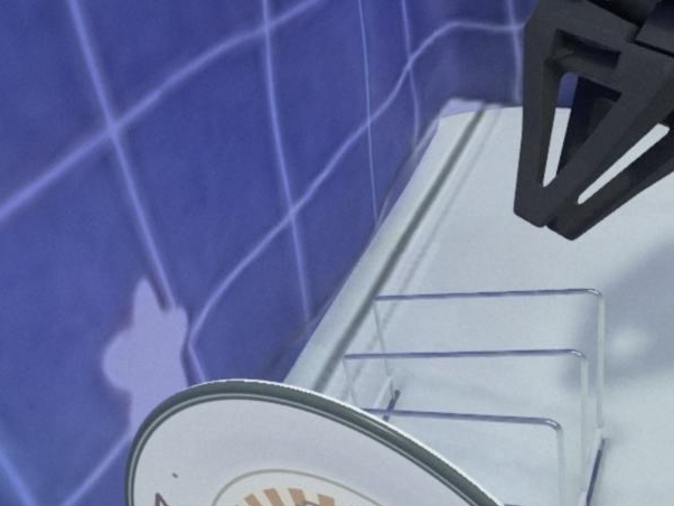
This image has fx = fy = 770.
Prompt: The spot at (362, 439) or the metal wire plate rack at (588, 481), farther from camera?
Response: the metal wire plate rack at (588, 481)

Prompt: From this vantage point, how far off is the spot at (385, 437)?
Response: 18.9 centimeters

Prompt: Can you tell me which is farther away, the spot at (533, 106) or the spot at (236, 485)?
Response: the spot at (533, 106)

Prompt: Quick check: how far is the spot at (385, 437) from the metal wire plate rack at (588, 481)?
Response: 18.8 centimeters

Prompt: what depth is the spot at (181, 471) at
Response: 25.2 centimeters

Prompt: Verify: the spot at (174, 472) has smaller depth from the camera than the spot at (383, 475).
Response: no

